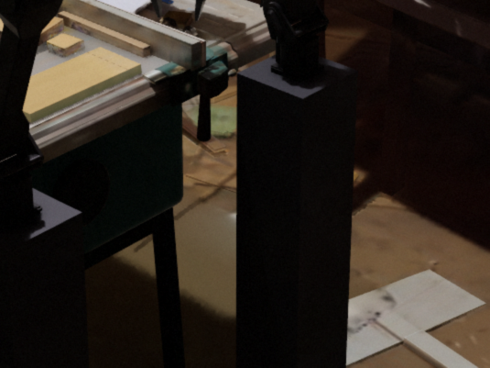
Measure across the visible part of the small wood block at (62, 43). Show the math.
Real size ≈ 5.5 cm
Opposite edges: (49, 39), (80, 49)
Apparent size = √((80 − 49)² + (49 − 39)²) = 33 px
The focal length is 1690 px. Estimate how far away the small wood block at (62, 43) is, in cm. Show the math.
Depth = focal length × real size / apparent size = 1690 × 5.5 / 33 = 281.7 cm
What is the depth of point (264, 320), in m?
2.922
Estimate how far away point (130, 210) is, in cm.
291.5
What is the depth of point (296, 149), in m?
2.714
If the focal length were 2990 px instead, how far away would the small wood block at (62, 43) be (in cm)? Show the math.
Depth = focal length × real size / apparent size = 2990 × 5.5 / 33 = 498.3 cm
